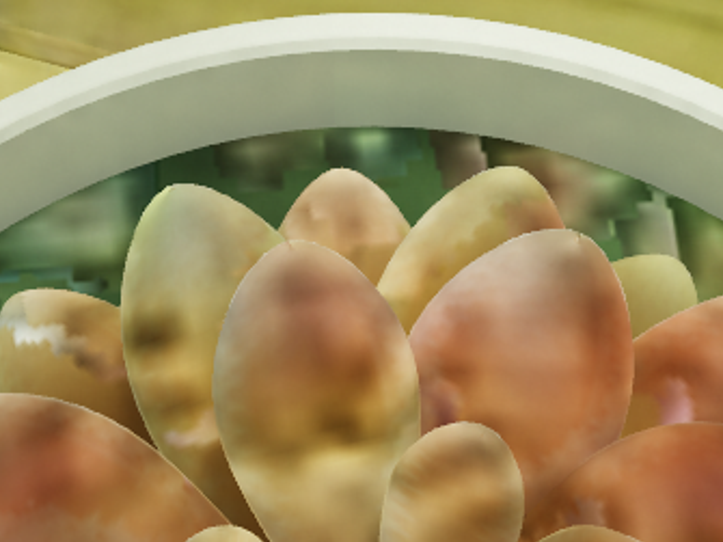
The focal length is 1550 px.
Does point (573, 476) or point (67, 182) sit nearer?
point (573, 476)

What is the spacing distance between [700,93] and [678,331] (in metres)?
0.018

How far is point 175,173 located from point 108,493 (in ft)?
0.115

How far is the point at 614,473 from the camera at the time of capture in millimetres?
77

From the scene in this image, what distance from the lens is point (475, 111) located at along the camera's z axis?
105 mm

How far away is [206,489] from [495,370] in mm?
20

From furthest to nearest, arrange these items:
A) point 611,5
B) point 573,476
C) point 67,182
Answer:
point 611,5 > point 67,182 > point 573,476

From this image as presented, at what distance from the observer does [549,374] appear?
77mm

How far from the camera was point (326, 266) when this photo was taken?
7.3 cm

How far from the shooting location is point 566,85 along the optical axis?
0.317 ft

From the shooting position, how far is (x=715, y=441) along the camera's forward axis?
0.237 feet

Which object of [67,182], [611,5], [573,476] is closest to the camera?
[573,476]

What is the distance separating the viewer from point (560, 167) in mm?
110

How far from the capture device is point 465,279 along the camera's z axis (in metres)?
0.077

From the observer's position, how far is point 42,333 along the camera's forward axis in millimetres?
95

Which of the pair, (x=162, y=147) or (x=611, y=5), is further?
(x=611, y=5)

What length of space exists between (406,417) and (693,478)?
0.015 meters

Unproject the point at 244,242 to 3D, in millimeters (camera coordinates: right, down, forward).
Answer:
(-7, -2, 87)

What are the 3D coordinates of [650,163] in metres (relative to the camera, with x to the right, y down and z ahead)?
(0.020, -0.007, 0.105)

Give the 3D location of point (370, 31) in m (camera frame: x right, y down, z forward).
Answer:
(0.001, -0.015, 0.095)

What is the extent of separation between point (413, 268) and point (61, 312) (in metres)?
0.022

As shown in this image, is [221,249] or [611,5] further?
[611,5]
